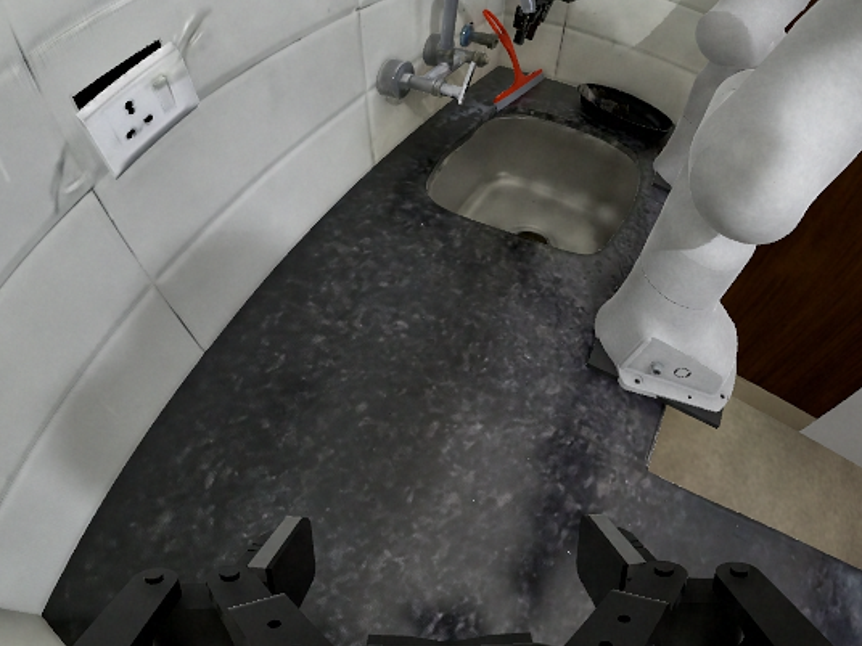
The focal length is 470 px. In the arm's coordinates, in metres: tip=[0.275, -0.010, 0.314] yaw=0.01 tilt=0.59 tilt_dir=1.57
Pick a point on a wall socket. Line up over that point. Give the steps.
Wall socket: pixel (111, 126)
Spot straight below the gripper: (439, 587)
Error right in the picture ≈ -0.306 m
Error up in the picture ≈ 0.325 m
Picture right, in the arm's axes = (cos(yaw), sin(yaw)) = (cos(0.01), sin(0.01)) = (1.000, 0.010)
Picture up, in the arm's axes = (-sin(yaw), cos(yaw)) = (-0.010, 1.000)
Move = error right · picture right + error up · picture up = -0.306 · (1.000, 0.010) + 0.325 · (-0.010, 1.000) = (-0.309, 0.322) m
Target = tip + move = (0.275, -0.010) + (-0.309, 0.322) = (-0.034, 0.312) m
Distance to move = √((-0.309)² + 0.322²) = 0.446 m
Already lined up (within 0.02 m)? 0.446 ≥ 0.02, so no
